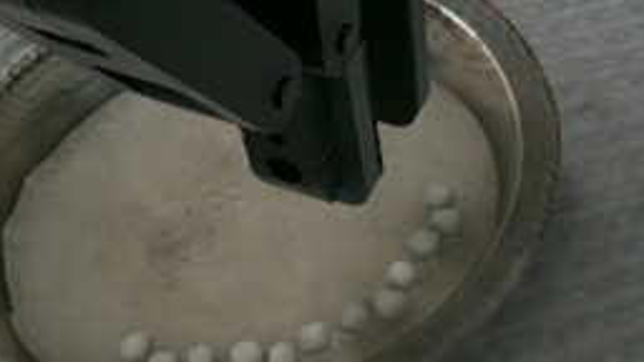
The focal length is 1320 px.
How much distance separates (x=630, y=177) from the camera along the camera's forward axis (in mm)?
308

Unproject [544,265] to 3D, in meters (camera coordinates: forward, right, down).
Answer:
(0.295, 0.050, 0.019)

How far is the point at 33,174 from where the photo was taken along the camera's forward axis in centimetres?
30.0

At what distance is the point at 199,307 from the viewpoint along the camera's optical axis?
26.6 centimetres

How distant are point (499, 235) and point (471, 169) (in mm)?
29

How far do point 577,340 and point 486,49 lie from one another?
0.218 ft

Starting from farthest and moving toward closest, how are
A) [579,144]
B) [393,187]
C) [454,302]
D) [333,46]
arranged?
[579,144]
[393,187]
[454,302]
[333,46]

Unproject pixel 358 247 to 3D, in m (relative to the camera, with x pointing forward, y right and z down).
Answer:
(0.271, 0.008, 0.014)

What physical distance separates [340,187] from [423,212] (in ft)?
0.167

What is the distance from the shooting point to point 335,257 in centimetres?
27.0

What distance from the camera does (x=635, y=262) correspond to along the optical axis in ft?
0.959

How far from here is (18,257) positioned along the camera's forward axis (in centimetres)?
28.4

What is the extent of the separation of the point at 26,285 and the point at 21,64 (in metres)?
0.051

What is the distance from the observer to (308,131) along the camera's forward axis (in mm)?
209

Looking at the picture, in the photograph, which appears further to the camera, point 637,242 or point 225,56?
point 637,242

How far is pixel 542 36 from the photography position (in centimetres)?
34.1

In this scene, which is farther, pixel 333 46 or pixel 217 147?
pixel 217 147
